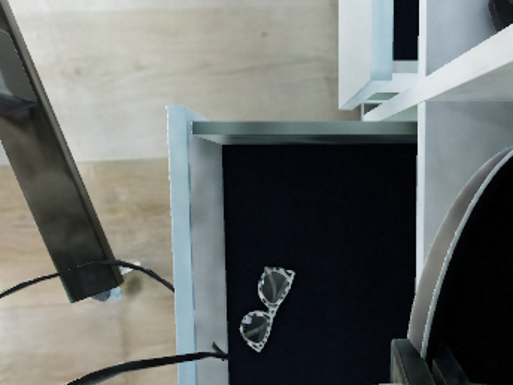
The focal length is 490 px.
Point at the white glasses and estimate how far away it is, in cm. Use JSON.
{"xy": [254, 329], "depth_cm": 67.6}
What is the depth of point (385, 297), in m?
0.702
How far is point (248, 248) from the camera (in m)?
0.678
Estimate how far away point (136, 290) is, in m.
0.810
